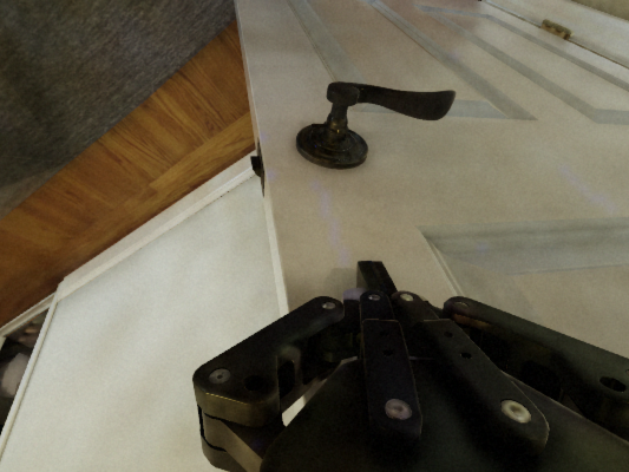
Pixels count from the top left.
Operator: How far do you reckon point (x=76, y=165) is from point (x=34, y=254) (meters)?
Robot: It comes to 0.601 meters.
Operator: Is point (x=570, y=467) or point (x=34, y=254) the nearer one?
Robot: Point (x=570, y=467) is the nearer one.
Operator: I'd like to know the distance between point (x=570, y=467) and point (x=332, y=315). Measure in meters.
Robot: Estimated: 0.068 meters.
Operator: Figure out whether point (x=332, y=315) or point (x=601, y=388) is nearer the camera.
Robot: Point (x=601, y=388) is the nearer one.
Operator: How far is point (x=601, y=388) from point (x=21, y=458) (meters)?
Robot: approx 1.625 meters
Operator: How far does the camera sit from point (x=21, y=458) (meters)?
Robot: 1.068 meters.
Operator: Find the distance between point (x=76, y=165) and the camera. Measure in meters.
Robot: 1.193 meters, roughly.
